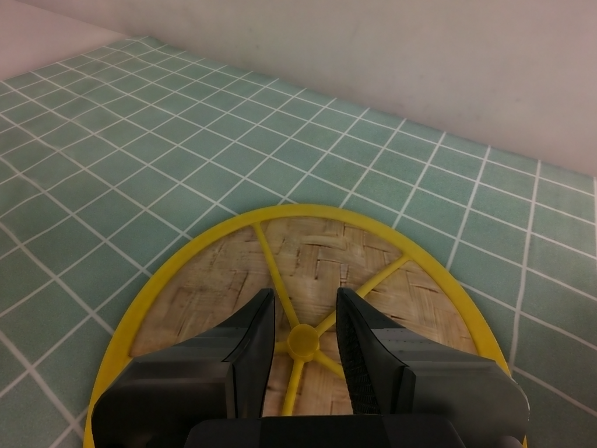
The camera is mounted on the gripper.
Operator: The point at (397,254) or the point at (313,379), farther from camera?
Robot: The point at (397,254)
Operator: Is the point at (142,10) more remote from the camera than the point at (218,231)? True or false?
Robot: True
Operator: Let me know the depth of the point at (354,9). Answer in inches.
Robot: 10.7 in
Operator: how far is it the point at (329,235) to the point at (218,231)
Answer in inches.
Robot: 3.2 in
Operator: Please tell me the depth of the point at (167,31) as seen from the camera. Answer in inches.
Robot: 17.2 in
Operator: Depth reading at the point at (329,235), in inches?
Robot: 7.2 in
